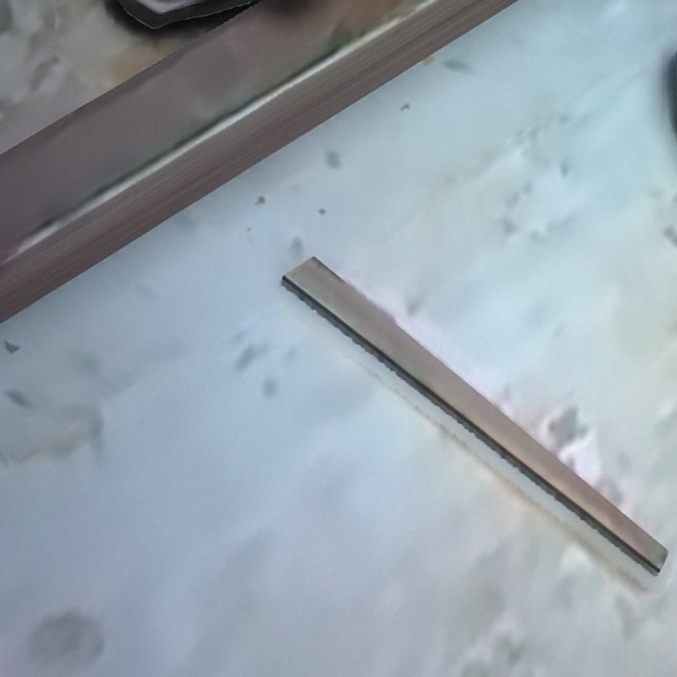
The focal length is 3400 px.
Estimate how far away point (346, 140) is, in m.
1.17
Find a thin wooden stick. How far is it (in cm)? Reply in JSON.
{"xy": [516, 442], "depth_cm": 112.8}
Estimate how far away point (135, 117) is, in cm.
109.7
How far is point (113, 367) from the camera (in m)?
1.11
